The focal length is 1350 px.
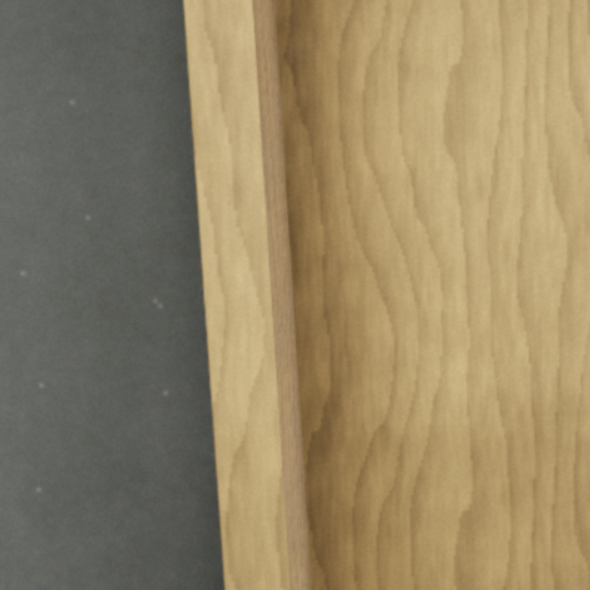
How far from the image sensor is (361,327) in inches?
7.68

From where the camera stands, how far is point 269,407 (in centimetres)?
16.1

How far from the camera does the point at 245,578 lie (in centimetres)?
16.3

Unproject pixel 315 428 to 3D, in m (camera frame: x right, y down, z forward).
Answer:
(0.003, 0.019, 0.197)

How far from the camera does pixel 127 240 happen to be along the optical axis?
0.201 metres

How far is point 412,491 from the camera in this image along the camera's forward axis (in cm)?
19.6

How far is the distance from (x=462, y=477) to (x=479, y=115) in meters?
0.052

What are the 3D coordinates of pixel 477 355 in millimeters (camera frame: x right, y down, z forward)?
(26, 9, 194)

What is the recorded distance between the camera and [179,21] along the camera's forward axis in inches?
7.78

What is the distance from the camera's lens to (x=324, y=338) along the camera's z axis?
195 mm

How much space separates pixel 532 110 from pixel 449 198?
0.056ft

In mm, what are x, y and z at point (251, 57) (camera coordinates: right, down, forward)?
(-5, -27, 158)

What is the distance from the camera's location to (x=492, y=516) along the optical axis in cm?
19.6

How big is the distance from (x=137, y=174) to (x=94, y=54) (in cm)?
1.8

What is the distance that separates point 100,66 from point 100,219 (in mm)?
22

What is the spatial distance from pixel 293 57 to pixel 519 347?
0.052 m

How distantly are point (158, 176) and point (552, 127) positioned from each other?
0.188 feet

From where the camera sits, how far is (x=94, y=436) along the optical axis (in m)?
0.204
